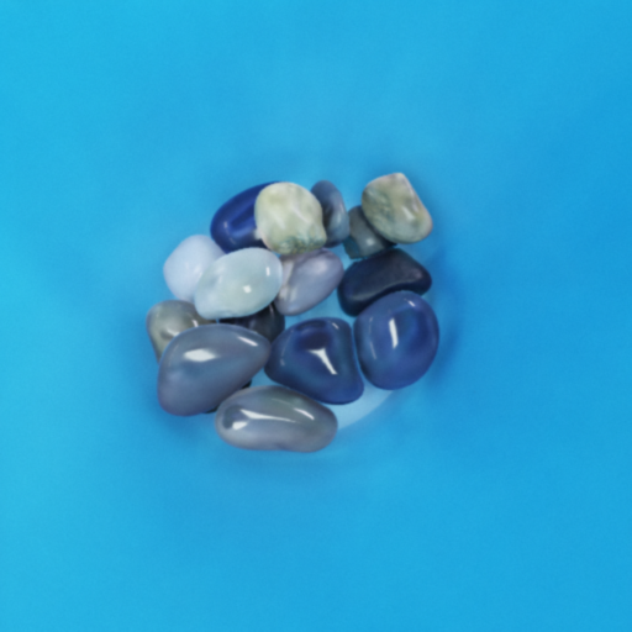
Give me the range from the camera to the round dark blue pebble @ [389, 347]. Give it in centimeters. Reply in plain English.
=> Depth: 11.0 centimeters.
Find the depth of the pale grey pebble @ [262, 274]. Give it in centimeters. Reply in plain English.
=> It's 11.1 centimeters away.
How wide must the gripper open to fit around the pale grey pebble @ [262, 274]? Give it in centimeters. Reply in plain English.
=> I'd say 4.6 centimeters.
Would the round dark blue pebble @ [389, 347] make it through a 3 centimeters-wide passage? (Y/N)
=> N
